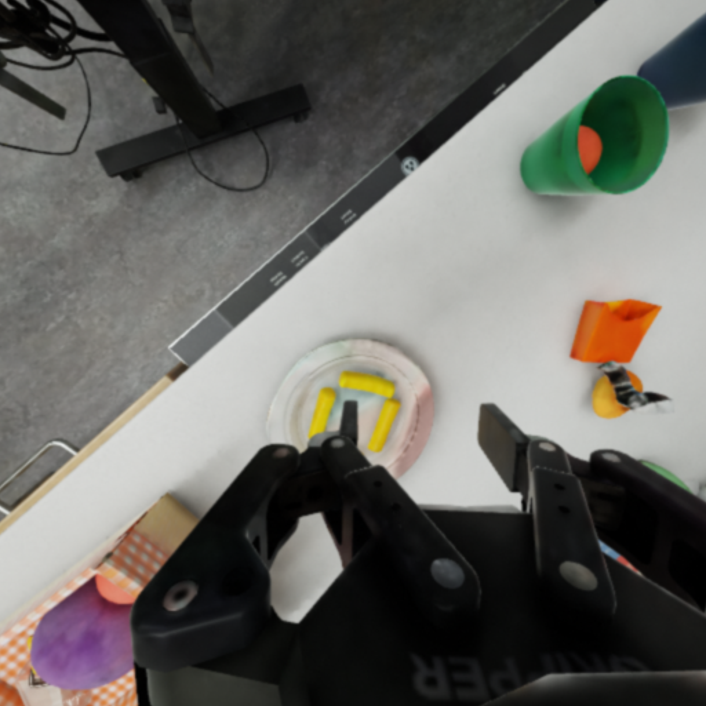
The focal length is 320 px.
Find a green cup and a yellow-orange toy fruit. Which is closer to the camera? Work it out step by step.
Green cup: at (550, 162), depth ≈ 25.9 cm
Yellow-orange toy fruit: at (611, 395), depth ≈ 33.8 cm
Comparison: 25.9 < 33.8
Answer: green cup
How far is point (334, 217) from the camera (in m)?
0.343
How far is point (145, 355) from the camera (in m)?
1.084
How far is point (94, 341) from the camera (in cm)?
104.7
